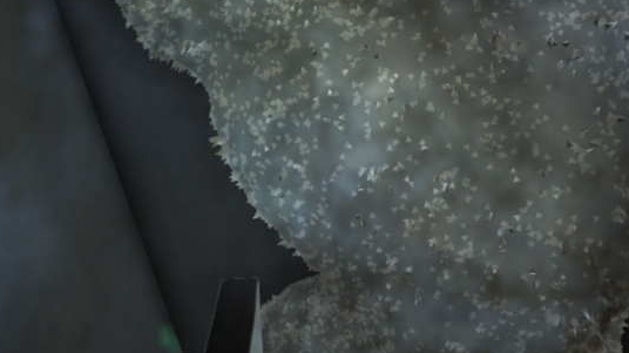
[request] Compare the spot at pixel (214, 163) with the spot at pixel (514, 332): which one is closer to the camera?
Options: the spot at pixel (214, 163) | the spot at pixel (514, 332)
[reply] the spot at pixel (514, 332)
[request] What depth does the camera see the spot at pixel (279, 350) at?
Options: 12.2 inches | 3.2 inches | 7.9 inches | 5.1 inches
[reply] 7.9 inches
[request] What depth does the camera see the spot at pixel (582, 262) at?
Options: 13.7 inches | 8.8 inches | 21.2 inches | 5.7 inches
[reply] 5.7 inches
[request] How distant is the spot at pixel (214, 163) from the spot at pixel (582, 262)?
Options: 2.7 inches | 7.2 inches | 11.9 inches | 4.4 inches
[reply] 4.4 inches
